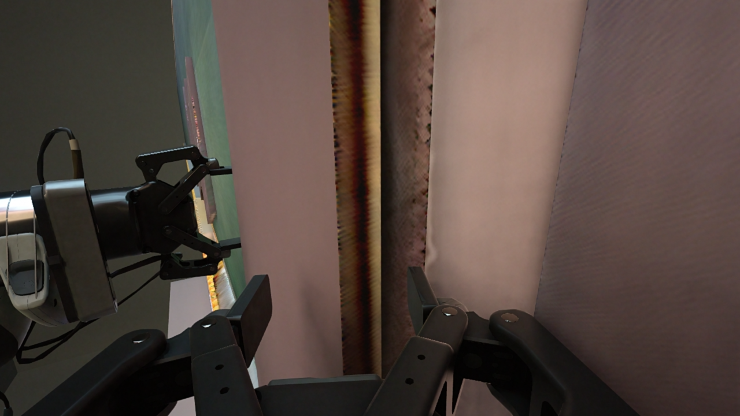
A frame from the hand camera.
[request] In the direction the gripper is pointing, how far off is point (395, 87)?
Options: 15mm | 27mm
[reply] 27mm
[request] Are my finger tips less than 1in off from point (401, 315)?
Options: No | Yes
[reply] No
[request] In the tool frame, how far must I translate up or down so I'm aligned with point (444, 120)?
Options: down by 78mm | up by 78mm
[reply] up by 78mm
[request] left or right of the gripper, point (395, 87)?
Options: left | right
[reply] right
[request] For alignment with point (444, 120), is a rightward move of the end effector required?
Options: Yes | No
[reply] Yes
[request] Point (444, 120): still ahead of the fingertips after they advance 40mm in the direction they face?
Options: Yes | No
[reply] No
